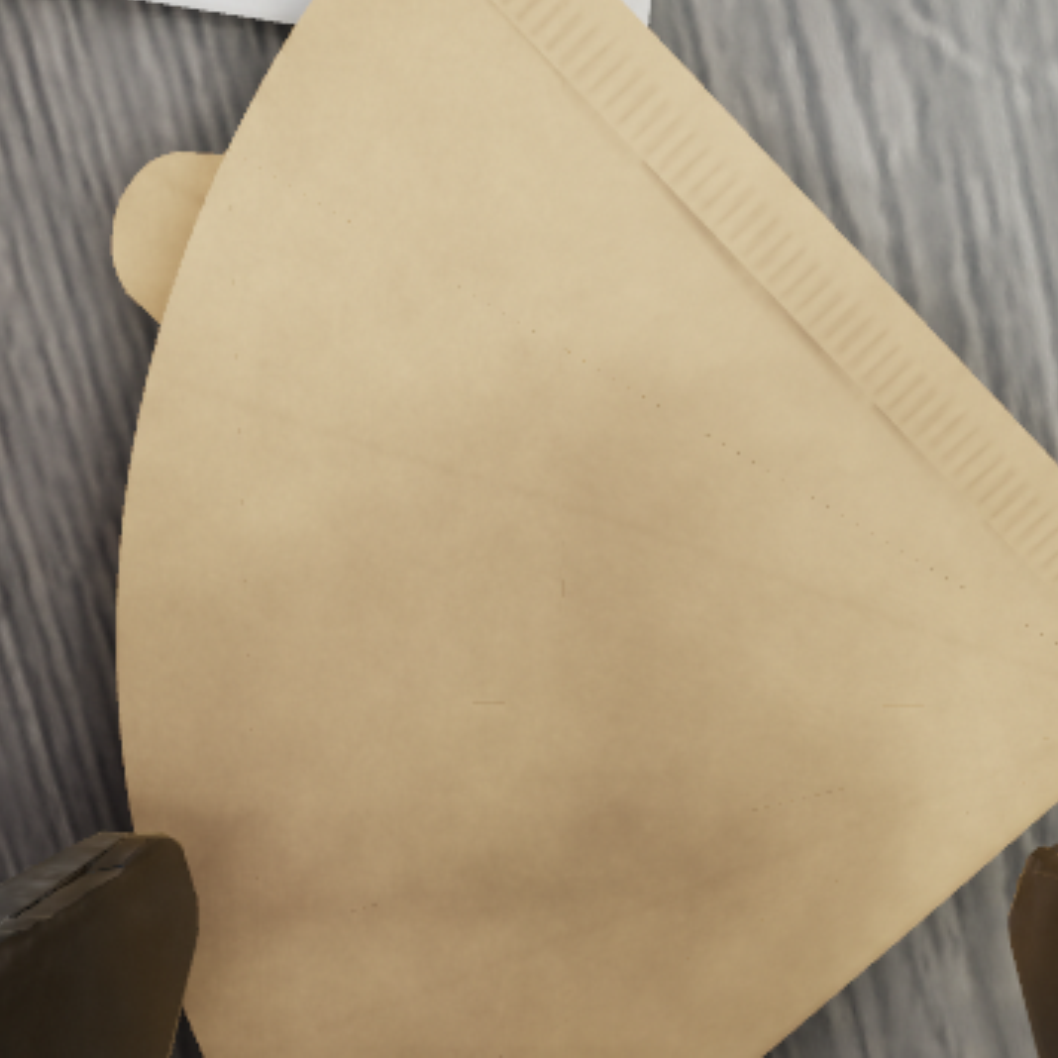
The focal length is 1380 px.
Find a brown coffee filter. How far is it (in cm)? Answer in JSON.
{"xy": [429, 711], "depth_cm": 14.5}
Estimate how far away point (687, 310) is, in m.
0.14
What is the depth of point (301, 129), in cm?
13.7
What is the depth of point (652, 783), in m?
0.15
